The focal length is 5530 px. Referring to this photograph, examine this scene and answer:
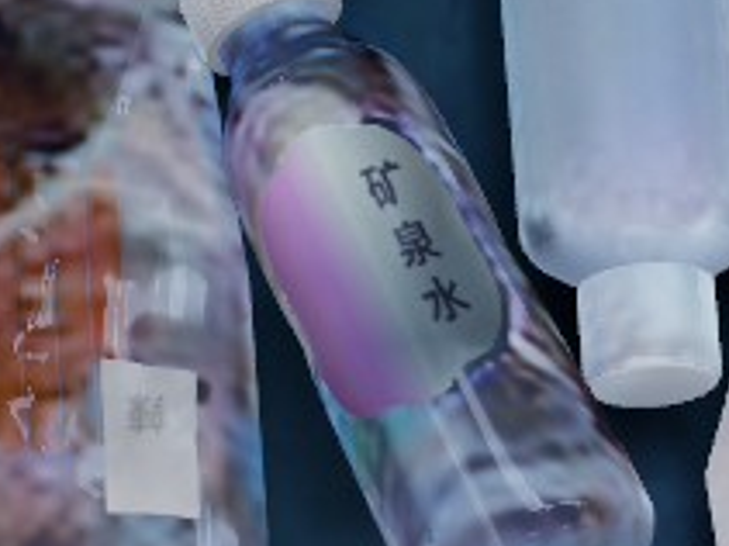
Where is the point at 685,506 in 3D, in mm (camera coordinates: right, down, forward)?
(69, 50, 1184)

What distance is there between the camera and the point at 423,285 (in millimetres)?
1150

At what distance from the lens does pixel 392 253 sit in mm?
1154

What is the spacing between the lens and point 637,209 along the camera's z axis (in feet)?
3.818

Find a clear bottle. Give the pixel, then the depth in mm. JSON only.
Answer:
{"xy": [468, 361], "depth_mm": 1143}

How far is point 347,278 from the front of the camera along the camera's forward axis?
3.793ft

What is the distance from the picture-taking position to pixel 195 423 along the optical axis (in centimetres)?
117.1

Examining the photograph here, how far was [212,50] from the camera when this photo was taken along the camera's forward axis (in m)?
1.197

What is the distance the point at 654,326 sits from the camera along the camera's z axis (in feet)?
3.808

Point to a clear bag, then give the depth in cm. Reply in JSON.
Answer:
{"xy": [36, 150], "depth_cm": 119.9}

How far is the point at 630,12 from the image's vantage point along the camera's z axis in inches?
46.39

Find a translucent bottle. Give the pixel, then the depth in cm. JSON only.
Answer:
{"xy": [675, 115], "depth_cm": 117.1}

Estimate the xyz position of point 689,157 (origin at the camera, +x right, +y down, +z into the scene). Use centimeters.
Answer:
(6.9, -2.4, 116.9)
